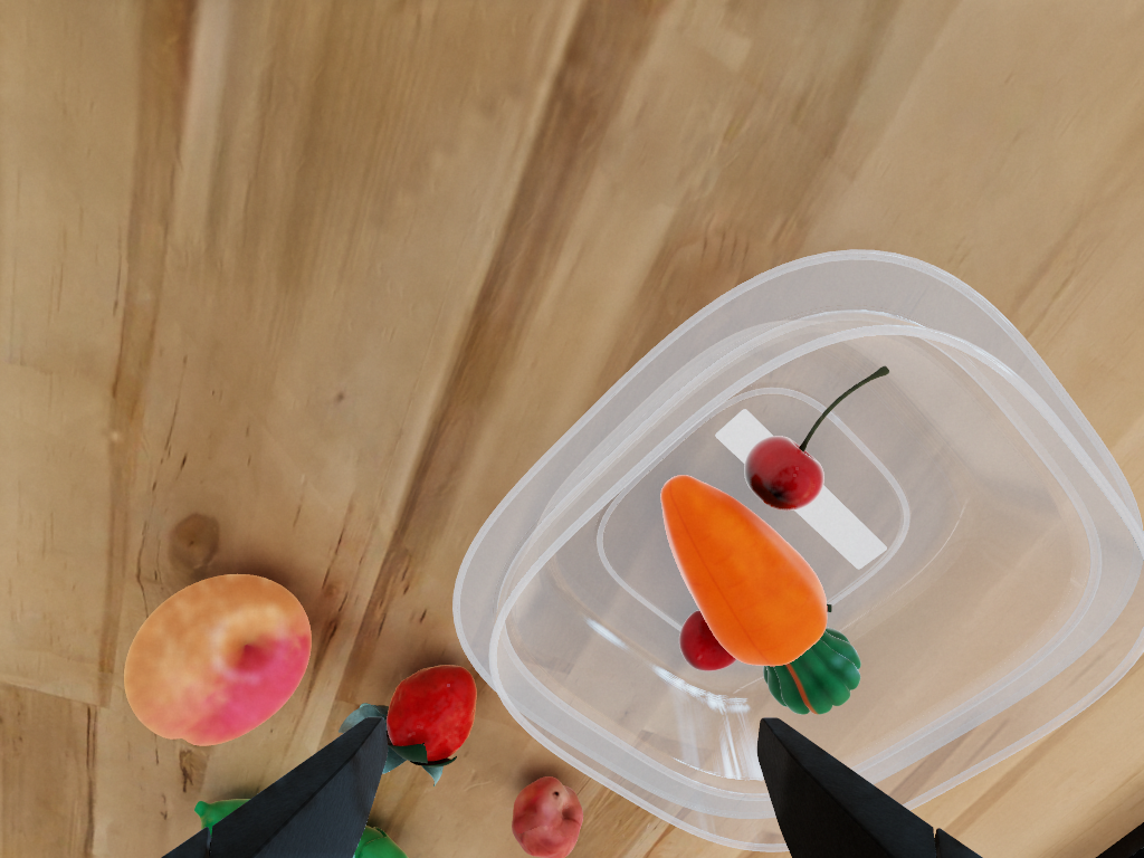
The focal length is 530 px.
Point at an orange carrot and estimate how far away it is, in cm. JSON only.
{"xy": [811, 675], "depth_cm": 17.6}
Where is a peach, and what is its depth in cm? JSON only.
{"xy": [192, 647], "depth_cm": 16.0}
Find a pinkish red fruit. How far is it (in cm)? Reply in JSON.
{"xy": [547, 836], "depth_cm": 22.6}
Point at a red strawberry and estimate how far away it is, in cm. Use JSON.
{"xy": [423, 706], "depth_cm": 19.7}
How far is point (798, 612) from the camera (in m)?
0.163
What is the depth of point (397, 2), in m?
0.133
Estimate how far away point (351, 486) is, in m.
0.189
